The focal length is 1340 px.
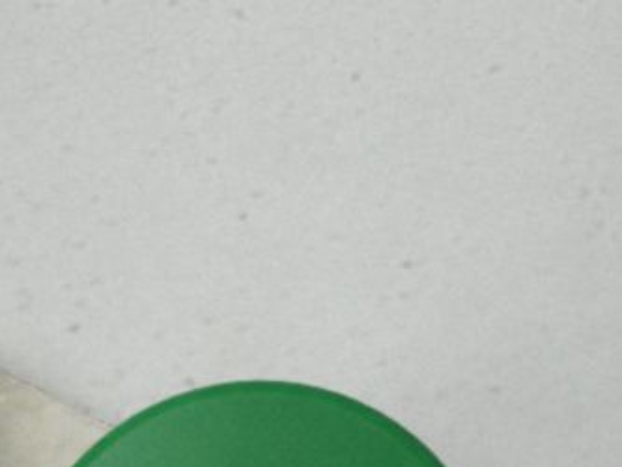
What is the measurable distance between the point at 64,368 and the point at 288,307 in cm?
4.9

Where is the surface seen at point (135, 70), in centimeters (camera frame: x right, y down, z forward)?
(-4.3, -4.0, 33.1)

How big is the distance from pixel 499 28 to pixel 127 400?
13.5 cm

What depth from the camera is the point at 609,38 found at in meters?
0.336

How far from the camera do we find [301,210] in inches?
12.02

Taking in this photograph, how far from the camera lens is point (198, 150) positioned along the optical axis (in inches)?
12.44

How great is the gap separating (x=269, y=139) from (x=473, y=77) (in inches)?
2.08

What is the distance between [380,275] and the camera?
0.966 feet

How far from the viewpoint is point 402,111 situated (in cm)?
32.2

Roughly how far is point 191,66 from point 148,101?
15 mm

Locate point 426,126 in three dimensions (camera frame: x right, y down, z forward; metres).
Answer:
(0.028, -0.026, 0.319)

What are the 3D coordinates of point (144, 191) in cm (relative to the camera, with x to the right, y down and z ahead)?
(-3.8, -1.0, 30.9)

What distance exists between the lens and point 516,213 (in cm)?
30.4

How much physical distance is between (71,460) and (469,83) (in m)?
0.134

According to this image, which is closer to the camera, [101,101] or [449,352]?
[449,352]

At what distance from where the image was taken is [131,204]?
307mm

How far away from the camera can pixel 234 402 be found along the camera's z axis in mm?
158

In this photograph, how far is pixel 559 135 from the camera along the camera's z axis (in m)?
0.317
